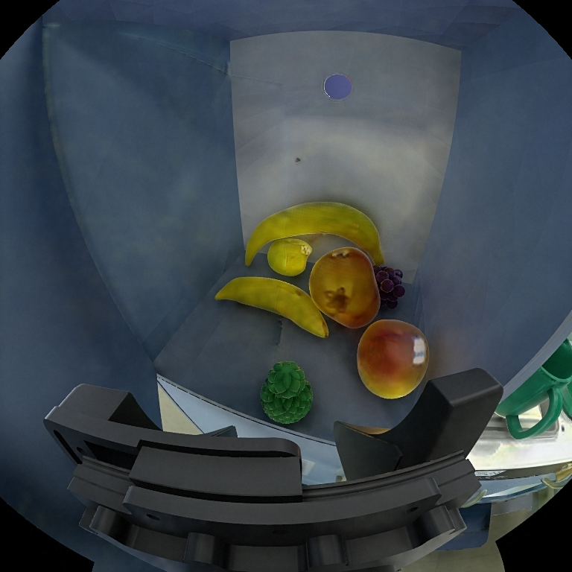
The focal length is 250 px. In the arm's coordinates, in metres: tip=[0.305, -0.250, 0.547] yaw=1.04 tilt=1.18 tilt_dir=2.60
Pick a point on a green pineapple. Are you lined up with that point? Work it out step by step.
Green pineapple: pixel (278, 390)
Going straight down, the gripper lands at: (287, 485)
Gap right in the picture ≈ -0.003 m
Gap up in the picture ≈ 0.026 m
Picture right, in the arm's axes = (cos(yaw), sin(yaw)) = (cos(1.04), sin(1.04)) = (0.506, 0.862)
Picture up, in the arm's axes = (-sin(yaw), cos(yaw)) = (-0.862, 0.506)
Move = gap right × picture right + gap up × picture up = -0.003 × (0.506, 0.862) + 0.026 × (-0.862, 0.506) = (-0.024, 0.011) m
Target = tip + move = (0.305, -0.250) + (-0.024, 0.011) = (0.281, -0.239) m
Length of the move = √((-0.024)² + 0.011²) = 0.026 m
Lined up (within 0.02 m)? 0.026 ≥ 0.02, so no
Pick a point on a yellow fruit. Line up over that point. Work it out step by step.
Yellow fruit: pixel (291, 303)
Going straight down, the gripper lands at: (287, 485)
Gap right in the picture ≈ 0.013 m
Gap up in the picture ≈ 0.136 m
Picture right, in the arm's axes = (cos(yaw), sin(yaw)) = (cos(1.04), sin(1.04)) = (0.506, 0.862)
Picture up, in the arm's axes = (-sin(yaw), cos(yaw)) = (-0.862, 0.506)
Move = gap right × picture right + gap up × picture up = 0.013 × (0.506, 0.862) + 0.136 × (-0.862, 0.506) = (-0.111, 0.080) m
Target = tip + move = (0.305, -0.250) + (-0.111, 0.080) = (0.194, -0.170) m
Length of the move = √((-0.111)² + 0.080²) = 0.137 m
Lined up to begin with (within 0.02 m)? 0.137 ≥ 0.02, so no
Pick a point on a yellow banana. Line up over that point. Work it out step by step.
Yellow banana: pixel (344, 214)
Going straight down, the gripper lands at: (287, 485)
Gap right in the picture ≈ 0.077 m
Gap up in the picture ≈ 0.206 m
Picture right, in the arm's axes = (cos(yaw), sin(yaw)) = (cos(1.04), sin(1.04)) = (0.506, 0.862)
Picture up, in the arm's axes = (-sin(yaw), cos(yaw)) = (-0.862, 0.506)
Move = gap right × picture right + gap up × picture up = 0.077 × (0.506, 0.862) + 0.206 × (-0.862, 0.506) = (-0.139, 0.171) m
Target = tip + move = (0.305, -0.250) + (-0.139, 0.171) = (0.166, -0.079) m
Length of the move = √((-0.139)² + 0.171²) = 0.220 m
Lined up to begin with (within 0.02 m)? 0.220 ≥ 0.02, so no
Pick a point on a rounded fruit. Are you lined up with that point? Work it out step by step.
Rounded fruit: pixel (339, 282)
Going straight down, the gripper lands at: (287, 485)
Gap right in the picture ≈ 0.056 m
Gap up in the picture ≈ 0.123 m
Picture right, in the arm's axes = (cos(yaw), sin(yaw)) = (cos(1.04), sin(1.04)) = (0.506, 0.862)
Picture up, in the arm's axes = (-sin(yaw), cos(yaw)) = (-0.862, 0.506)
Move = gap right × picture right + gap up × picture up = 0.056 × (0.506, 0.862) + 0.123 × (-0.862, 0.506) = (-0.078, 0.111) m
Target = tip + move = (0.305, -0.250) + (-0.078, 0.111) = (0.227, -0.139) m
Length of the move = √((-0.078)² + 0.111²) = 0.136 m
Lined up (within 0.02 m)? 0.136 ≥ 0.02, so no
